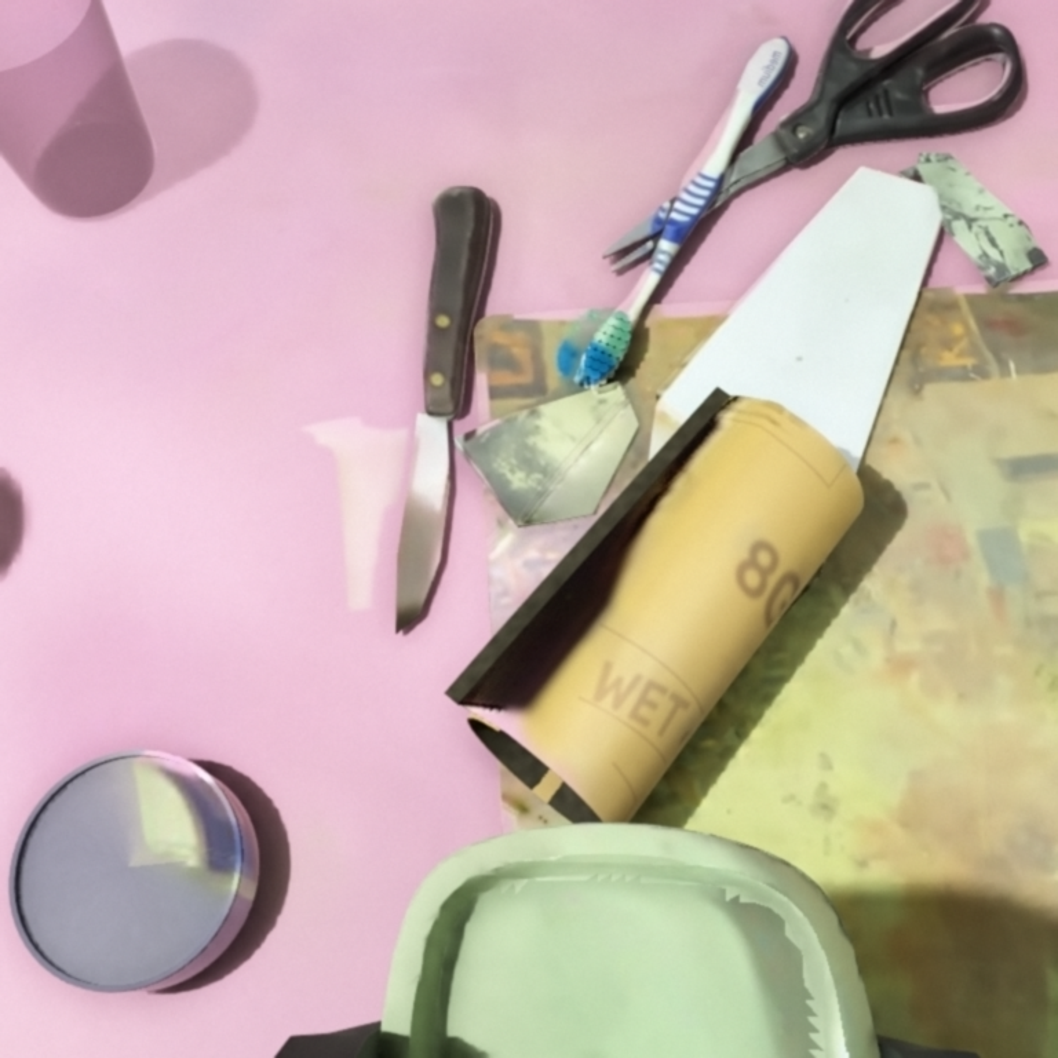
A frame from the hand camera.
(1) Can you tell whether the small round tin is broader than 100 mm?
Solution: no
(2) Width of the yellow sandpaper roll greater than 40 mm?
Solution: yes
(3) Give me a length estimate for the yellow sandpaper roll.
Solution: Maybe 144 mm.
